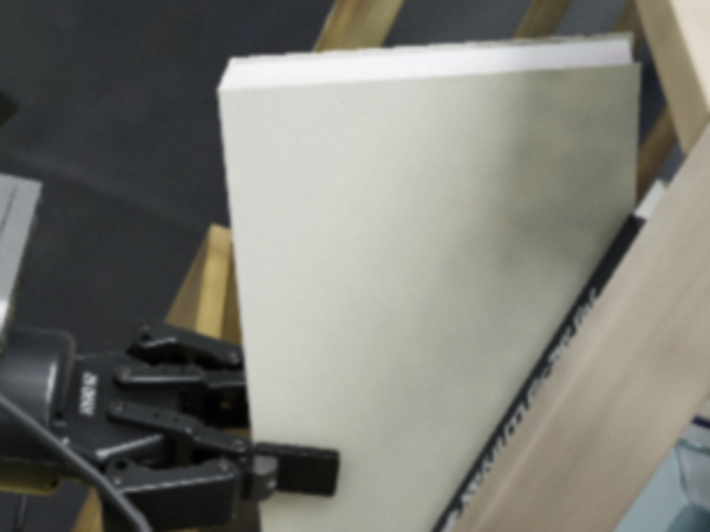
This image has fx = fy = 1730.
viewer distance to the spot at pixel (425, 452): 76.5cm
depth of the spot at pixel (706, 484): 56.3cm
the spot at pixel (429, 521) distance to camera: 78.4cm
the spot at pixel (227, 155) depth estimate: 69.6cm
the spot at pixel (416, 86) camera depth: 68.0cm
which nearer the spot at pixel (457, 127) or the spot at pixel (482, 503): The spot at pixel (482, 503)
